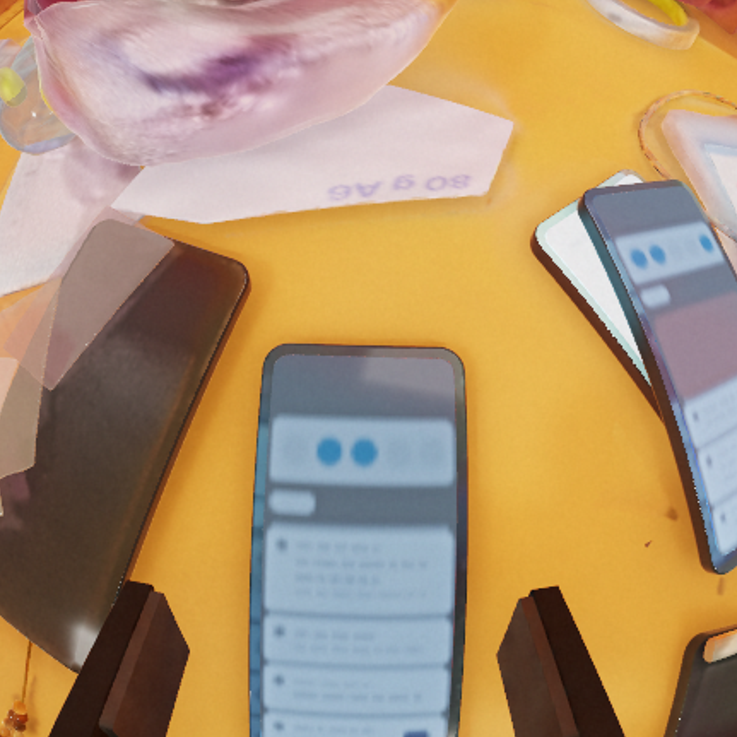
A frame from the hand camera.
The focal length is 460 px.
distance camera the lit phone at (317, 602)
[A] 83 cm [B] 24 cm [C] 45 cm [D] 13 cm
=> [D]
Check which of the surface at (635, 209) and the tape roll at (684, 36) is farther from the camera.
[A] the surface at (635, 209) [B] the tape roll at (684, 36)
=> [B]
Straight-line distance, the pink plastic bag at (327, 48) to the tape roll at (684, 36)?
[A] 63 cm [B] 13 cm [C] 135 cm [D] 29 cm
=> [D]
Along the viewing direction, how far away is the surface at (385, 199)?
[A] 17 cm [B] 29 cm
=> [A]
